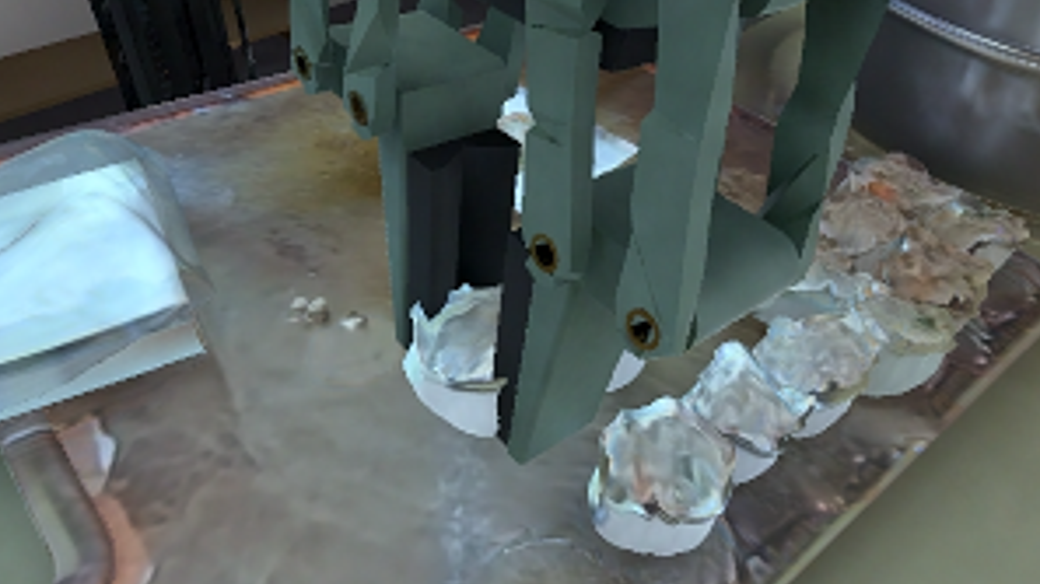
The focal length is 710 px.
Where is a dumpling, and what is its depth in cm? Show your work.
Location: (453, 389)
Edge pixels: (449, 294), (459, 430)
Span in pixels = √((459 − 449)² + (430 − 294)²) = 136 px
Real span ≈ 3.0 cm
Distance from the camera = focal length × real span / span in pixels = 710 × 3.0 / 136 = 15.7 cm
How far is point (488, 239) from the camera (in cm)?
15.0
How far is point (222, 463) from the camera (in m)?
0.185
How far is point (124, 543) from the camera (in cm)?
16.8
